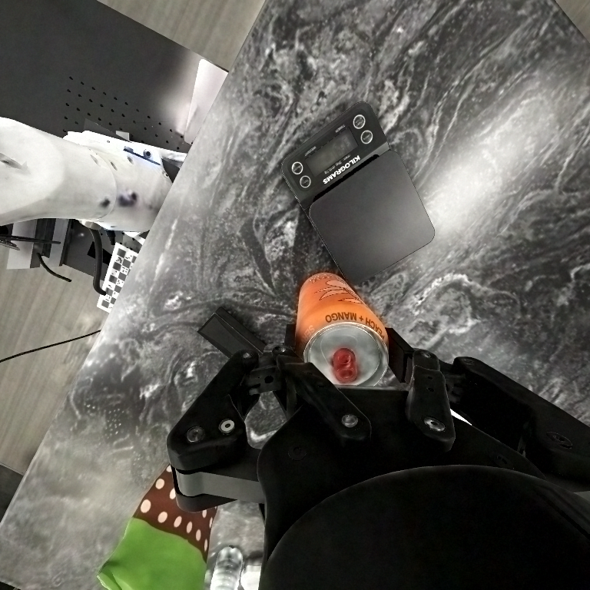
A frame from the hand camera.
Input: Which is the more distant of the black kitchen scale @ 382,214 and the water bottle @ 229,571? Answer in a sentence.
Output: Depth comparison of the black kitchen scale @ 382,214 and the water bottle @ 229,571: the farther is the water bottle.
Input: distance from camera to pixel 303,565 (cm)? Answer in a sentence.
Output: Along the camera's viewing axis, pixel 303,565 is 3.4 centimeters out.
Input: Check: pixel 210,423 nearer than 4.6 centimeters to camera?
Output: nope
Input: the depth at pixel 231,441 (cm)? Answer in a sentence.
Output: From where the picture was taken, pixel 231,441 is about 6.7 centimeters away.
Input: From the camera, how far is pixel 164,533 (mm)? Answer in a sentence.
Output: Seen from the camera, pixel 164,533 lies at a depth of 313 millimeters.
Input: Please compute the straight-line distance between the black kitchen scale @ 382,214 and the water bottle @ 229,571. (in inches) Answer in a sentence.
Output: Measured in 3D, the distance from the black kitchen scale @ 382,214 to the water bottle @ 229,571 is 31.5 inches.
